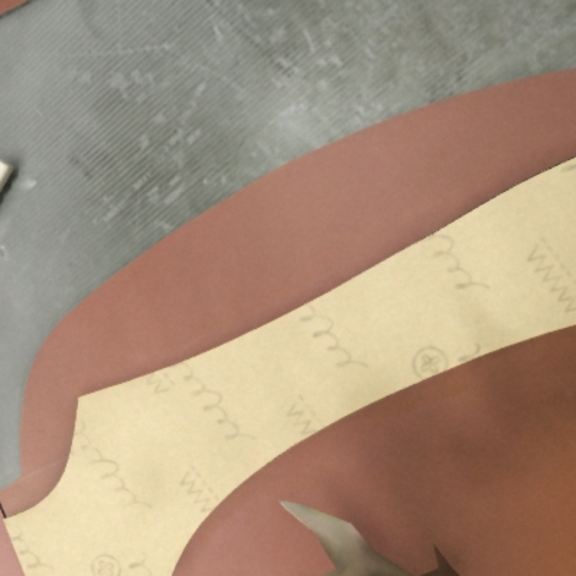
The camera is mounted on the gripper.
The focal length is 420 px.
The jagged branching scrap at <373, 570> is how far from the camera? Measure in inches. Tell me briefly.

Seen from the camera, the jagged branching scrap at <373, 570> lies at a depth of 5.6in.

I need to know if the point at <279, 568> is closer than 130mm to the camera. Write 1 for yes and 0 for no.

0

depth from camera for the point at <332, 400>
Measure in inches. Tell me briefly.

The range from the camera to the point at <332, 400> is 8.0in.

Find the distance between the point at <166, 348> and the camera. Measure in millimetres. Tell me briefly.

The camera sees the point at <166, 348> at a depth of 225mm.

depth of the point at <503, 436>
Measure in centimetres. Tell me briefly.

The point at <503, 436> sits 18.7cm from the camera.

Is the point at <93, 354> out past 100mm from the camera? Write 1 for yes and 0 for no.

1

